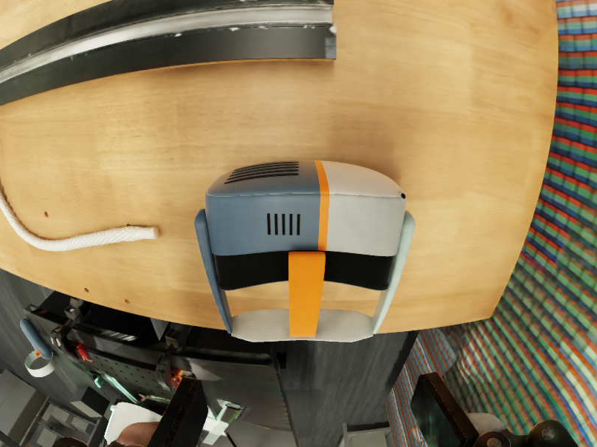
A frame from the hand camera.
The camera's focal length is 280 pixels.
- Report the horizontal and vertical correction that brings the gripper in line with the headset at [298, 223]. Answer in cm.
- left: 0.4 centimeters; up: 4.7 centimeters
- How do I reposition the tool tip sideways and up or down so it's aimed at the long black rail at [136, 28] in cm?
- left: 13.7 centimeters; up: 20.2 centimeters
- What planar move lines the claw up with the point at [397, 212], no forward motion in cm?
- right: 6.8 centimeters; up: 5.3 centimeters
